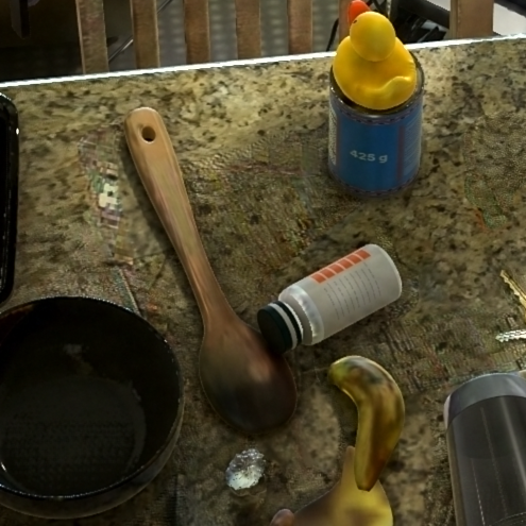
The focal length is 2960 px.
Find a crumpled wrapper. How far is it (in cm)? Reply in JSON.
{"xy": [250, 469], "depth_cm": 219.4}
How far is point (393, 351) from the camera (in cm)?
230.0
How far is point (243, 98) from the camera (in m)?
2.450
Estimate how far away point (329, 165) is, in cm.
239.9
